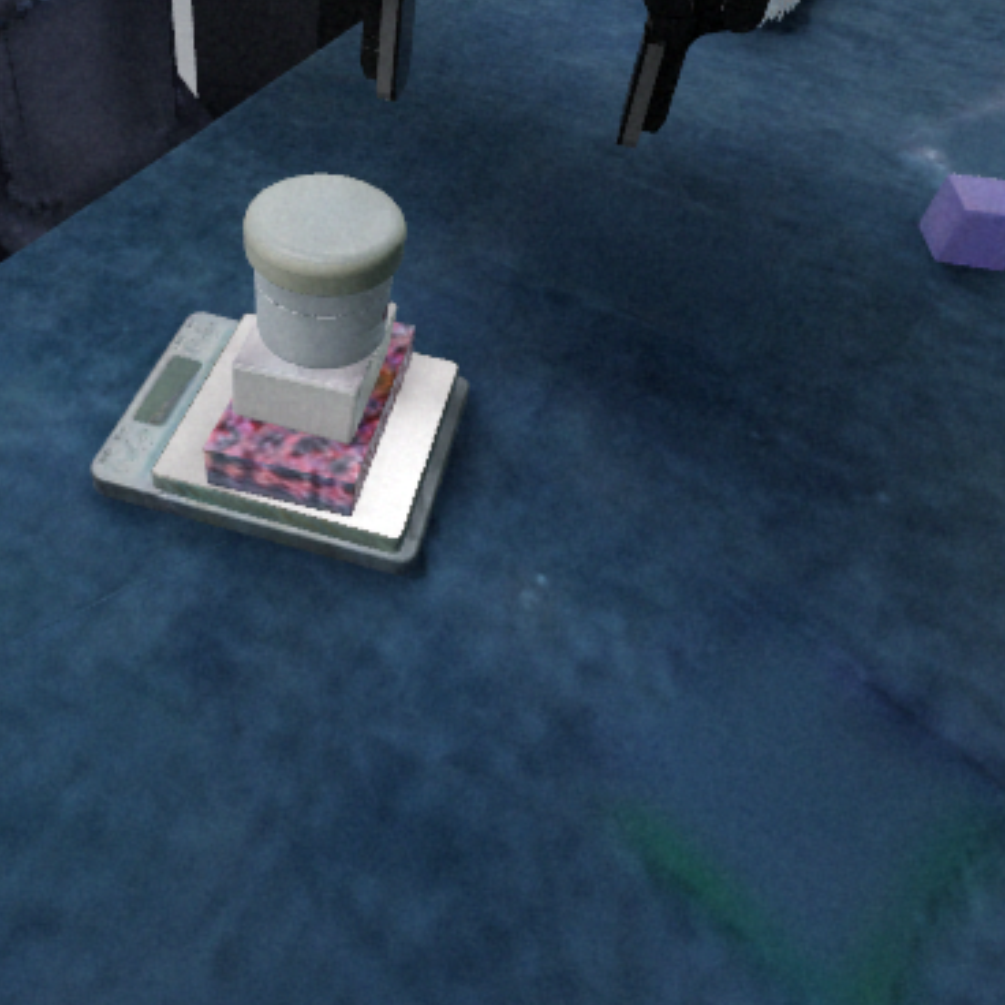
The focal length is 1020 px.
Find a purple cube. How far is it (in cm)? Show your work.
Position in the image: (965, 219)
Opposite edges: (971, 267), (984, 177)
Apparent size = √((984 − 971)² + (267 − 177)²) = 91 px
Real size ≈ 4.8 cm
Depth = focal length × real size / apparent size = 1020 × 4.8 / 91 = 53.8 cm
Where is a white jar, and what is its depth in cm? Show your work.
Position in the image: (323, 326)
Opposite edges: (256, 318), (387, 323)
Apparent size = √((387 − 256)² + (323 − 318)²) = 131 px
Real size ≈ 4.6 cm
Depth = focal length × real size / apparent size = 1020 × 4.6 / 131 = 35.8 cm
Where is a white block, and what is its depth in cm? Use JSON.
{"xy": [279, 383], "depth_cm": 36.5}
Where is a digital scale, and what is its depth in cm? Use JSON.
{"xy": [157, 438], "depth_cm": 40.8}
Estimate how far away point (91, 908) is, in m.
0.29
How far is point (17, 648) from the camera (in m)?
0.35
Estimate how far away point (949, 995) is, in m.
0.29
